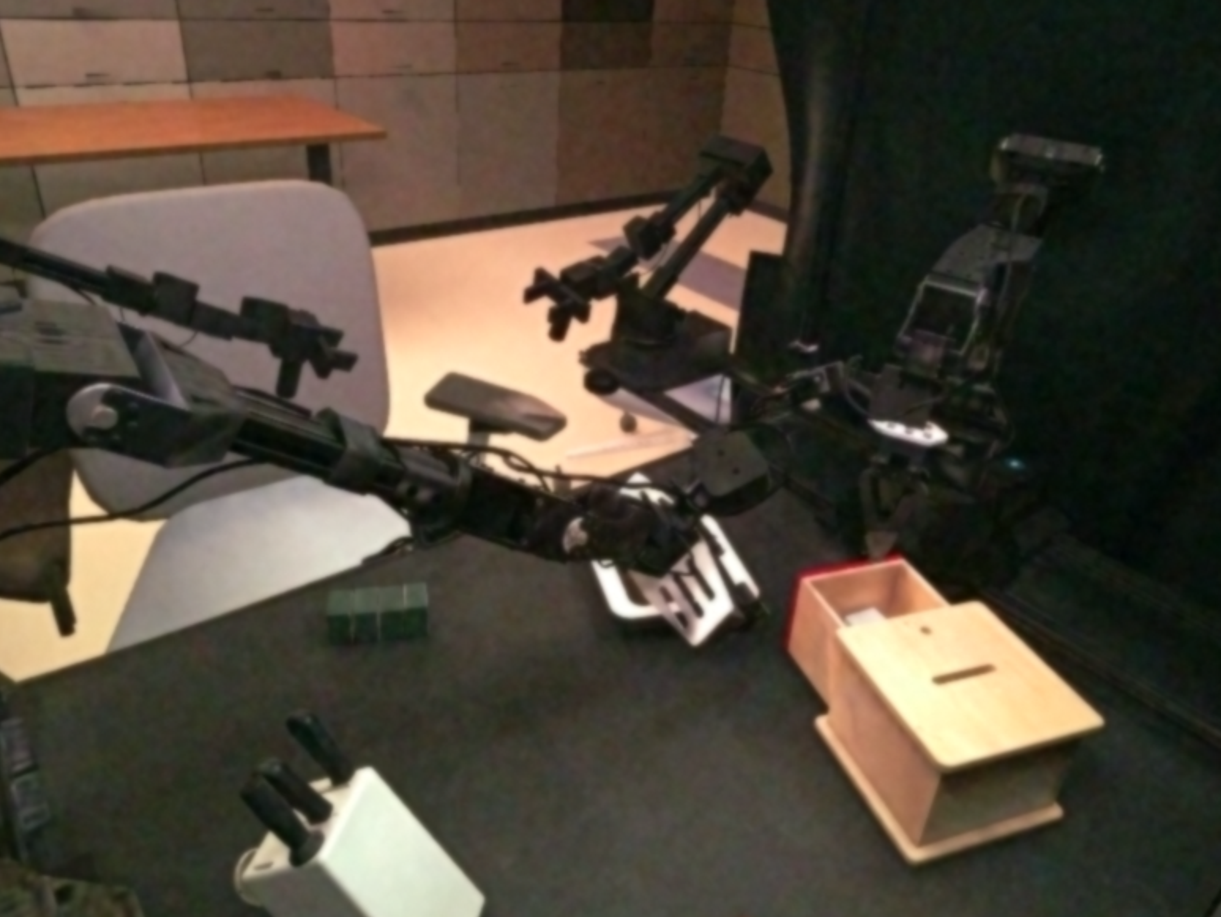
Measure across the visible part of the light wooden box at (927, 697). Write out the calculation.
Actual size ≈ 18.1 cm
Edges: (837, 759), (1017, 637)
Size in the image = √((1017 − 837)² + (759 − 637)²) = 217 px
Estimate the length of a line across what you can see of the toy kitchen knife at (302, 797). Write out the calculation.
Actual size ≈ 5.6 cm
Edges: (259, 760), (328, 820)
Size in the image = √((328 − 259)² + (820 − 760)²) = 91 px
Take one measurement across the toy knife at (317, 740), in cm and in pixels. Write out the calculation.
Actual size ≈ 5.7 cm
Edges: (302, 708), (340, 788)
Size in the image = √((340 − 302)² + (788 − 708)²) = 89 px
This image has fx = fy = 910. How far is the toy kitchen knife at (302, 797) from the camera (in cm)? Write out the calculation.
Distance = focal length × actual size / size in the image = 910 × 5.6 / 91 = 56.0 cm
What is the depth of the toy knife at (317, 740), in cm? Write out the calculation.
Distance = focal length × actual size / size in the image = 910 × 5.7 / 89 = 58.3 cm
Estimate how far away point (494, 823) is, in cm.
69.6
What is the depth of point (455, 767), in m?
0.739
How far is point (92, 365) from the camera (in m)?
0.371
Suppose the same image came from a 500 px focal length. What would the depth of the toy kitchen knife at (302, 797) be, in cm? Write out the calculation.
Distance = focal length × actual size / size in the image = 500 × 5.6 / 91 = 30.8 cm
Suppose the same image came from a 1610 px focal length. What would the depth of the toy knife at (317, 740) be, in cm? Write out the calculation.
Distance = focal length × actual size / size in the image = 1610 × 5.7 / 89 = 103.1 cm
